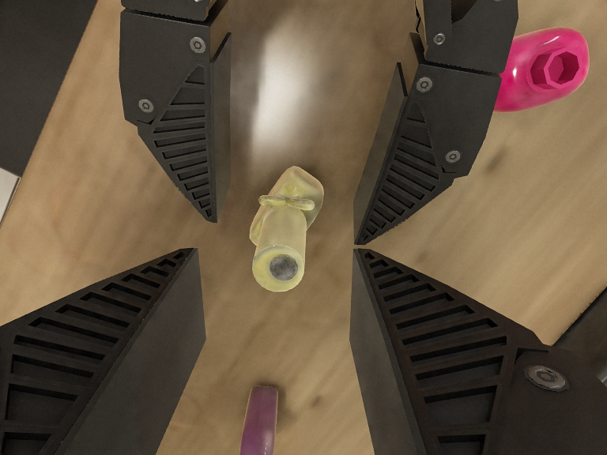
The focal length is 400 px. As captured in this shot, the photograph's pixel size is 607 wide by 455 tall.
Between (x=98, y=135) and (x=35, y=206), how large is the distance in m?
0.051

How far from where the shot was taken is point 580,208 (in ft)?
0.663

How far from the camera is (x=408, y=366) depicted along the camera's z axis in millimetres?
59

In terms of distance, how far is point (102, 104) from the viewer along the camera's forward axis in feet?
0.612

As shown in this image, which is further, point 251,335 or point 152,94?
point 251,335

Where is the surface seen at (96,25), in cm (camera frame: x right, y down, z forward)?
(-9.1, -8.9, 17.6)

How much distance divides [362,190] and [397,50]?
68 mm

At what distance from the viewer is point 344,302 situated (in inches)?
8.63

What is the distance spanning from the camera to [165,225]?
0.205m

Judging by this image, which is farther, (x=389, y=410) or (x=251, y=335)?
(x=251, y=335)

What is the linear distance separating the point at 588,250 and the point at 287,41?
185 millimetres

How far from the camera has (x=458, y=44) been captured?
10.7 centimetres

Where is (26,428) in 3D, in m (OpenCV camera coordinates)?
(-0.034, 0.024, 0.049)

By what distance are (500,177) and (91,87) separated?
19.9cm

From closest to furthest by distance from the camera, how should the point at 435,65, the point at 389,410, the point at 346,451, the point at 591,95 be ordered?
the point at 389,410
the point at 435,65
the point at 591,95
the point at 346,451

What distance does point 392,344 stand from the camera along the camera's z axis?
0.211 ft

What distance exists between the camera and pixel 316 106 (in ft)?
0.612
